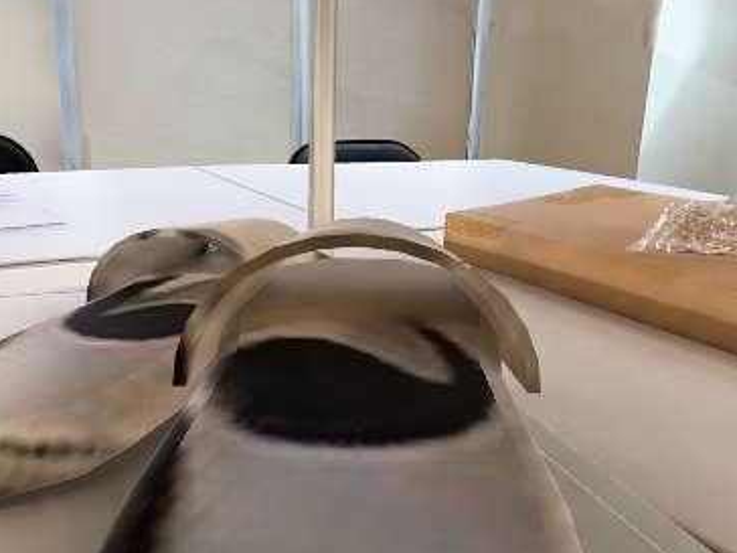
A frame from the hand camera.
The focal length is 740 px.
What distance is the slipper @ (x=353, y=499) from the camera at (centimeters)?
About 13.9 centimeters.
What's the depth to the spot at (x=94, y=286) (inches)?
About 15.7 inches.
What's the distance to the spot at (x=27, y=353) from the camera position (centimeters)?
About 30.4 centimeters.
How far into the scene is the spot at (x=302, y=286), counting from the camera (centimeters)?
About 30.7 centimeters.
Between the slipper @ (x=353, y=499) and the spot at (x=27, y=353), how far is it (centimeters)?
About 21.4 centimeters.
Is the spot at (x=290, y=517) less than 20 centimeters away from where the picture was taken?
Yep.
